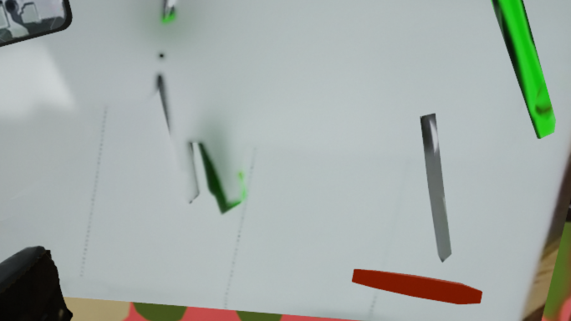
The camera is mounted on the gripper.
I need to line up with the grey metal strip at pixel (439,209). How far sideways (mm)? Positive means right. +85
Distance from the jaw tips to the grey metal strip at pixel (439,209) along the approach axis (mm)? 187
